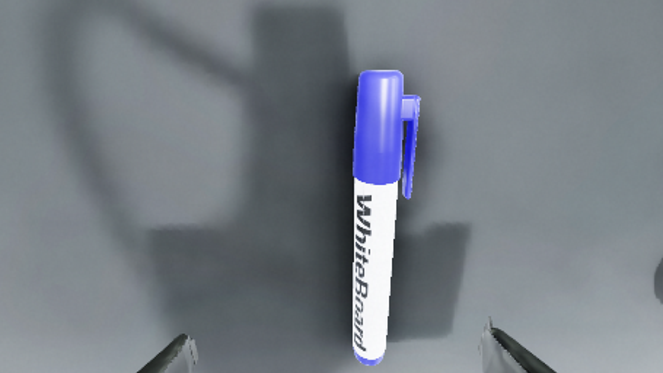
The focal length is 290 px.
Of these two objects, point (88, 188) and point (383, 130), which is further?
point (88, 188)

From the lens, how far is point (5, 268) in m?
0.132

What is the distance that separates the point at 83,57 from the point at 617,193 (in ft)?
0.710

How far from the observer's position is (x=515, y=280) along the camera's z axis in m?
0.142

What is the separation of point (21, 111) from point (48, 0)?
4.3cm

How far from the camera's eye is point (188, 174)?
117 millimetres

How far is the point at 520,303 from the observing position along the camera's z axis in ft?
0.485

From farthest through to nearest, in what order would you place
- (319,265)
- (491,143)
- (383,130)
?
(319,265) > (491,143) > (383,130)

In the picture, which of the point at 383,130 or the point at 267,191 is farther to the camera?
the point at 267,191

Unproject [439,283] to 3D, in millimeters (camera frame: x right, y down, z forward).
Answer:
(52, 47, 142)

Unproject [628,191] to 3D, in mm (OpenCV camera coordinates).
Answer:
(127, 2, 125)

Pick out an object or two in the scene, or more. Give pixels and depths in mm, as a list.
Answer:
- white marker (381, 225): 108 mm

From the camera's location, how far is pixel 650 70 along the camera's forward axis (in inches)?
4.21

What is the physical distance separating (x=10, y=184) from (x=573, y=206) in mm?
239

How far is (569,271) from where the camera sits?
0.462ft

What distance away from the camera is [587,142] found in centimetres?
11.7

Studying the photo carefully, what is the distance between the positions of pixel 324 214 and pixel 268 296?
0.053 meters

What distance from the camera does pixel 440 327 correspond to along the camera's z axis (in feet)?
0.501
